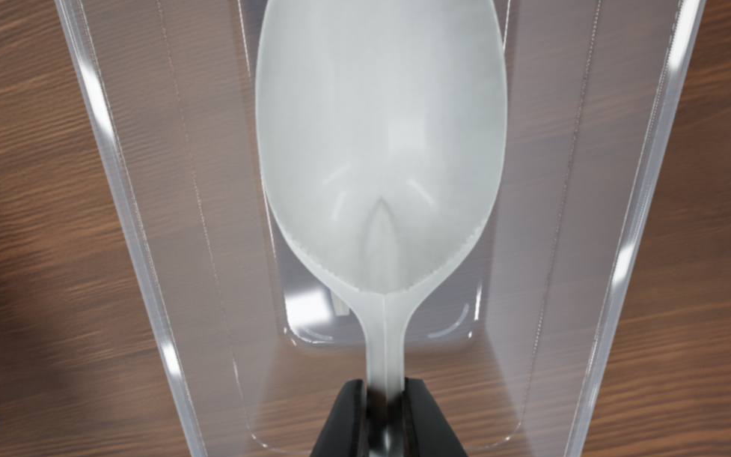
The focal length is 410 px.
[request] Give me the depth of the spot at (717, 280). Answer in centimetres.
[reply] 22.7 centimetres
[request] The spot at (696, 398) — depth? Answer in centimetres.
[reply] 26.3 centimetres
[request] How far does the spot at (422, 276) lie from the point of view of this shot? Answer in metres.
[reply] 0.071 metres
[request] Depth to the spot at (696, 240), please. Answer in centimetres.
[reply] 21.7 centimetres
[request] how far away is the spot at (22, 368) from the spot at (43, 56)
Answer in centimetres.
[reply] 18.9 centimetres
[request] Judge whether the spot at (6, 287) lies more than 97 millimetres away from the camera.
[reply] yes
